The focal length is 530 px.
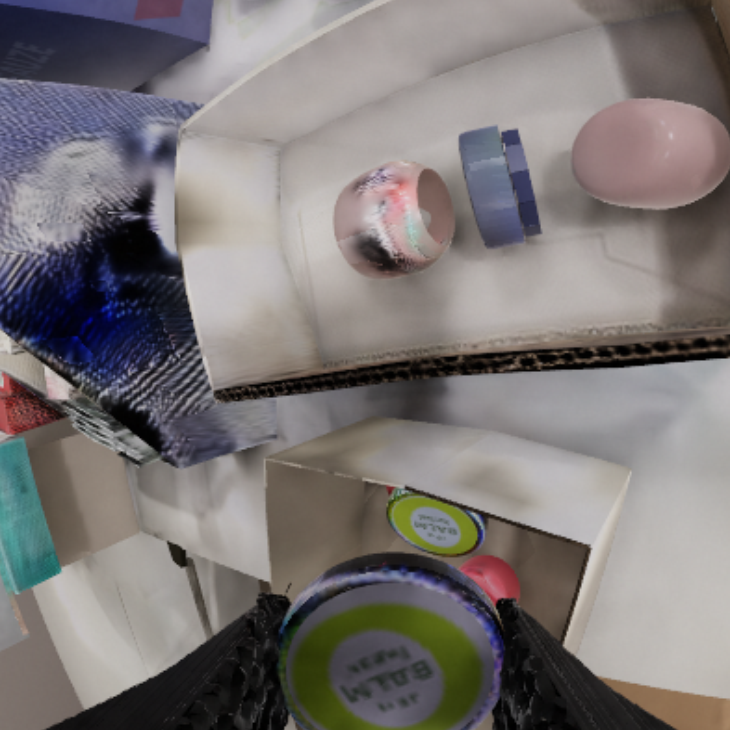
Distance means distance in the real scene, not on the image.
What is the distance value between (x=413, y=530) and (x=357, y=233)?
0.11 metres

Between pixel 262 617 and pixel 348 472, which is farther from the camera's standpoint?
pixel 348 472

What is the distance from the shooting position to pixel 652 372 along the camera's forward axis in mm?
151

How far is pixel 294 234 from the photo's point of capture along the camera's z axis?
22.9 cm

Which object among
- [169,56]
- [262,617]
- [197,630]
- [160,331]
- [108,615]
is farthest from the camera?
[108,615]

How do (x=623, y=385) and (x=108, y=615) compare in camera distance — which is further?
(x=108, y=615)

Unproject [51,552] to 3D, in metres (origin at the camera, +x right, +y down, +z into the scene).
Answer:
(-0.200, 0.107, 0.277)

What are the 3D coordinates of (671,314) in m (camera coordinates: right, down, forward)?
(0.093, -0.018, 0.143)

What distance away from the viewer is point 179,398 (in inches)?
8.26

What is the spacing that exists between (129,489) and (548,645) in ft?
1.20

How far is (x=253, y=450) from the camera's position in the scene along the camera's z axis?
27.1 centimetres

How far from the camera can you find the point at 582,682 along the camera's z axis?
53 mm

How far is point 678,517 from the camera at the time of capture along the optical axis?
150 mm

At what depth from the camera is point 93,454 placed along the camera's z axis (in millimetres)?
344

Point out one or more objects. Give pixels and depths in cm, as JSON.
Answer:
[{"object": "red box", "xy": [32, 409], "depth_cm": 25.5}]

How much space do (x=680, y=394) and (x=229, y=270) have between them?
0.557 ft

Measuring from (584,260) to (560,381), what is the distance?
42mm

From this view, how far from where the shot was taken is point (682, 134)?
0.328 ft
